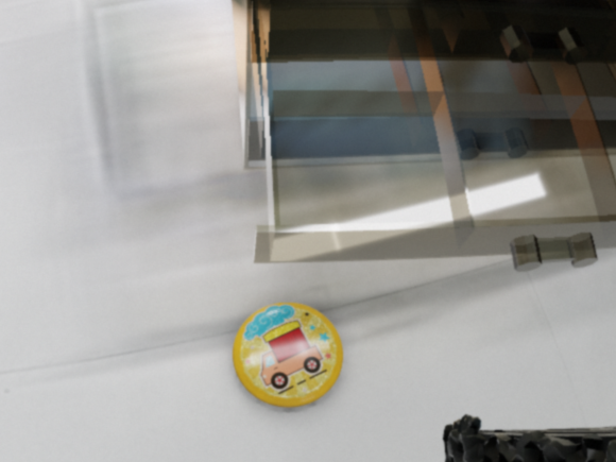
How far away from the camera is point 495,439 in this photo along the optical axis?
2.97 inches

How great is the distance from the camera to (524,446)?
66 mm

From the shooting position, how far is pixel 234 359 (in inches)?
9.21

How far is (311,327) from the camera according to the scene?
24.1 centimetres

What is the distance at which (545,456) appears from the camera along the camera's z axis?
0.203ft

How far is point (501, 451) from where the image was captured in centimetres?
7.2

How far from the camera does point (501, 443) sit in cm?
7.2

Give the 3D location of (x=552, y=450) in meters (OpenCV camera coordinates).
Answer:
(0.027, 0.024, 0.061)

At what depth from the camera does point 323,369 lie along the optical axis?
0.765 ft

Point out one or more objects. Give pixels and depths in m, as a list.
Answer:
- translucent brown drawer box (417, 24): 0.214 m
- round yellow cartoon badge (283, 371): 0.231 m

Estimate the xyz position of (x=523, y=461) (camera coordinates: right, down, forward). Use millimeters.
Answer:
(25, 27, 66)
